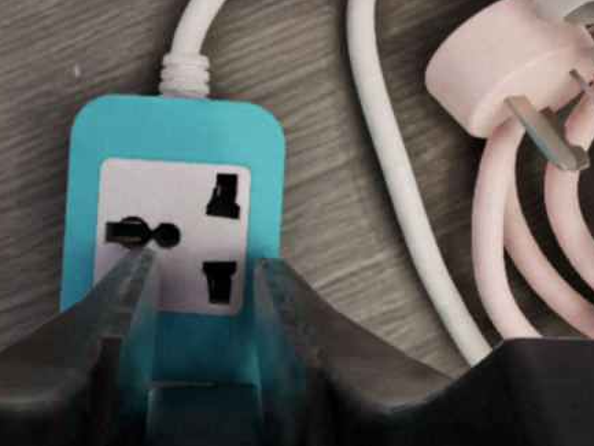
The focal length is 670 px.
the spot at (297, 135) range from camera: 182 mm.
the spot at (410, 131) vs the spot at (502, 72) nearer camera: The spot at (502, 72).
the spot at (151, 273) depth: 127 mm.
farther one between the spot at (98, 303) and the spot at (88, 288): The spot at (88, 288).
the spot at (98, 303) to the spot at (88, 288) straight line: 50 mm.
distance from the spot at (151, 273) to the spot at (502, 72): 89 mm.
